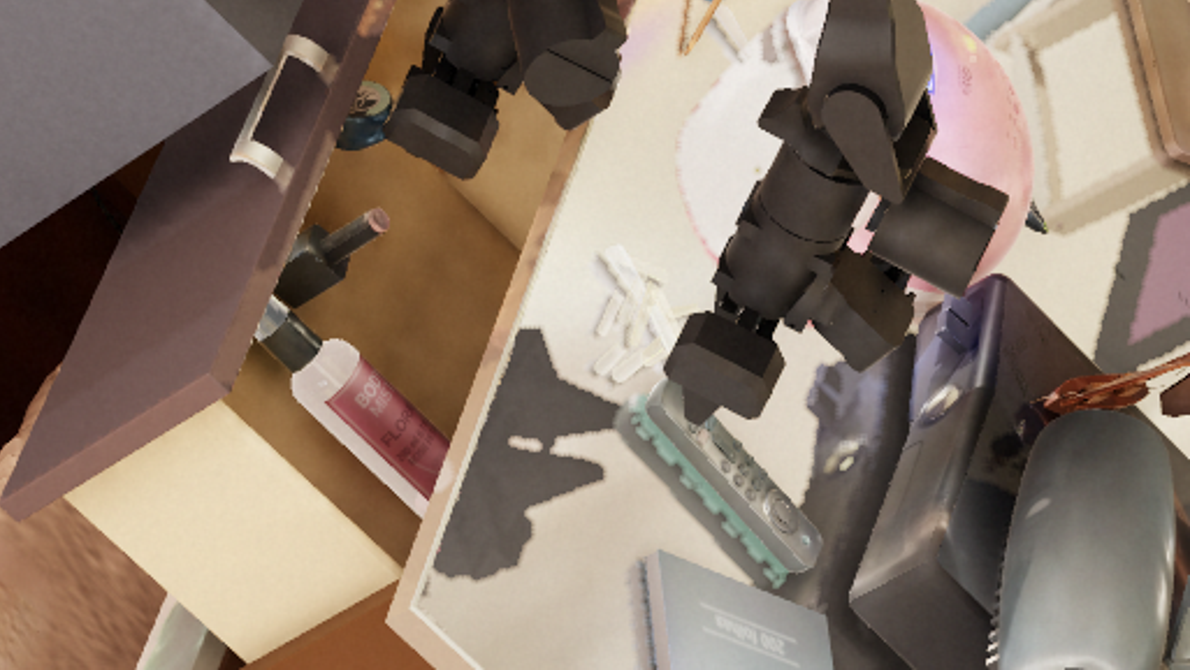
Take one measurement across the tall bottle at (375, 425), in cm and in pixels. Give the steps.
Physical size ~ 4.6 cm
Edge pixels: (351, 451), (403, 396)
Size in the image = sqrt((403 - 351)**2 + (451 - 396)**2) = 76 px
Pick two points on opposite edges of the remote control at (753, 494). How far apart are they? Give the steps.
Physical size ~ 14.7 cm
Edge pixels: (654, 385), (815, 563)
Size in the image = sqrt((815 - 654)**2 + (563 - 385)**2) = 240 px
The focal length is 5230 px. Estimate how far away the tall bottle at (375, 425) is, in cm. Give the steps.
Depth = focal length * physical size / size in the image = 5230 * 4.6 / 76 = 316.6 cm
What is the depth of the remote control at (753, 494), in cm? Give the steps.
Depth = focal length * physical size / size in the image = 5230 * 14.7 / 240 = 320.3 cm
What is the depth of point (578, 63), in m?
3.030
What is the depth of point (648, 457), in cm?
307.7
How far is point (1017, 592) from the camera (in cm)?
306.4
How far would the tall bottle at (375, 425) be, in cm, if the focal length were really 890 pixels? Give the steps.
Depth = focal length * physical size / size in the image = 890 * 4.6 / 76 = 53.9 cm
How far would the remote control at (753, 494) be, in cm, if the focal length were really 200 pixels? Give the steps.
Depth = focal length * physical size / size in the image = 200 * 14.7 / 240 = 12.2 cm
